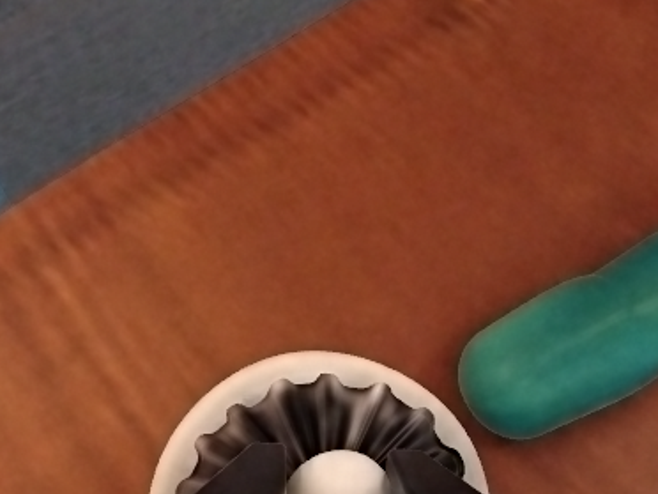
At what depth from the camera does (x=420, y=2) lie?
0.746ft

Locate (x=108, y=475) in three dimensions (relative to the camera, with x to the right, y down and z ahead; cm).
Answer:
(-4.4, 4.5, 17.5)

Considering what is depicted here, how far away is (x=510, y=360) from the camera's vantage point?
170 mm

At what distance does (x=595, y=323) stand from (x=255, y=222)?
74 mm

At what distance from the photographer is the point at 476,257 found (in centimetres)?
20.1

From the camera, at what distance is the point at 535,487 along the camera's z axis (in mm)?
182

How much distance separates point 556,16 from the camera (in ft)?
0.752

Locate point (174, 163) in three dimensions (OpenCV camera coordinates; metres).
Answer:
(-0.035, -0.019, 0.204)

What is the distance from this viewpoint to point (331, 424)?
0.394 ft

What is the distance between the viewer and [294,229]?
0.656 feet

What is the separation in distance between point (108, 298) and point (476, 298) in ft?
0.259

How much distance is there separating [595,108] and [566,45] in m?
0.018

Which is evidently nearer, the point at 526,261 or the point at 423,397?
the point at 423,397

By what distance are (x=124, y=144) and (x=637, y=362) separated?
11.8 centimetres

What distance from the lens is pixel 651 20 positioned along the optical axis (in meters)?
0.231

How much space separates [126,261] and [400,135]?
0.069m

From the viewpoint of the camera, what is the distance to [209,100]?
21.1 centimetres

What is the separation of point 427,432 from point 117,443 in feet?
0.264

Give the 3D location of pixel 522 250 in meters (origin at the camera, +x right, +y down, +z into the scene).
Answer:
(0.043, 0.001, 0.203)
